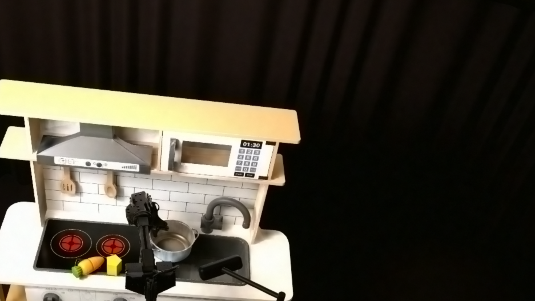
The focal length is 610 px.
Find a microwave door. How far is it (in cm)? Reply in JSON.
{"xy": [206, 149], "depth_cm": 149.3}
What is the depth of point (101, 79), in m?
2.274
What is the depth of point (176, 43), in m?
2.223
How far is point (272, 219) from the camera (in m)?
2.655
